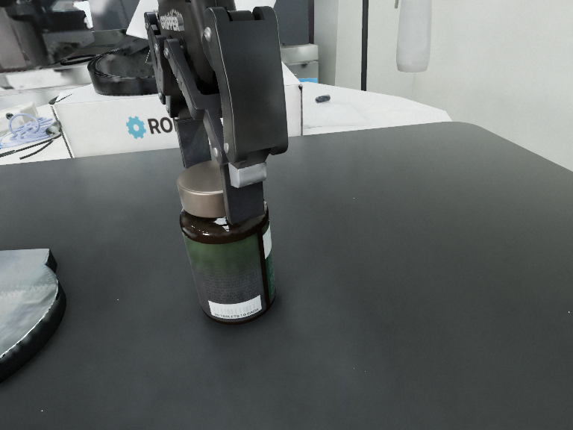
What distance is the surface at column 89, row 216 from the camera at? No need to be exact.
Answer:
43 cm
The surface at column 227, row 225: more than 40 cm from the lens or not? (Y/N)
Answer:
N
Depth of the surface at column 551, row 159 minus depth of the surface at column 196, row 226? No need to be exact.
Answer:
111 cm
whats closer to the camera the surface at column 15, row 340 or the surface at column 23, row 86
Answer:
the surface at column 15, row 340
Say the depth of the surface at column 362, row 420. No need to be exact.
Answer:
20 cm
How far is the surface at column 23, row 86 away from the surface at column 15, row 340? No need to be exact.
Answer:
154 cm
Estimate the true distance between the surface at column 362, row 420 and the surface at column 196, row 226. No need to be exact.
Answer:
16 cm
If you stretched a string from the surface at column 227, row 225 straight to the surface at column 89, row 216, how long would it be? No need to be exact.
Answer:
29 cm
